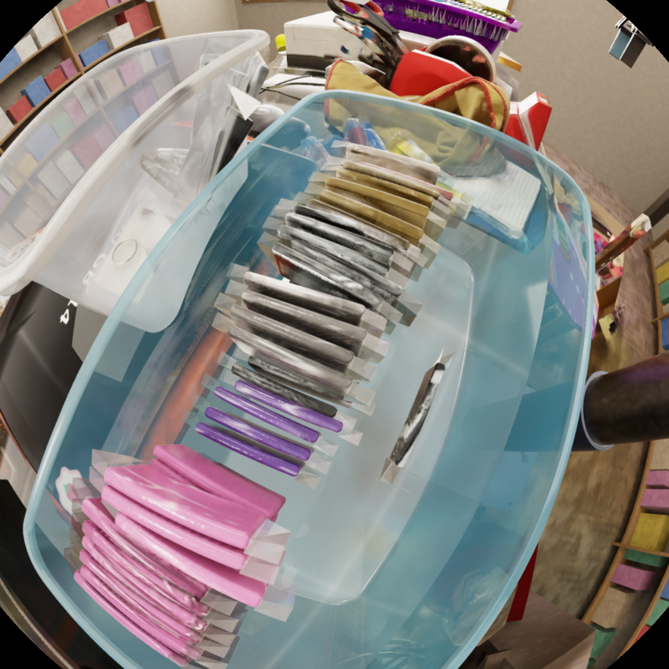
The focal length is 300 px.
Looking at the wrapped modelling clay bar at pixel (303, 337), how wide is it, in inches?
Maybe 1.8 in.

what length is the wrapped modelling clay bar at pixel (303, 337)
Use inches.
I'd guess 3.6 in.

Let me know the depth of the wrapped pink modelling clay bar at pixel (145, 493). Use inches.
Estimated at 3.4 in.

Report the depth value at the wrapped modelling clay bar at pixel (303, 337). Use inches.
5.5 in.

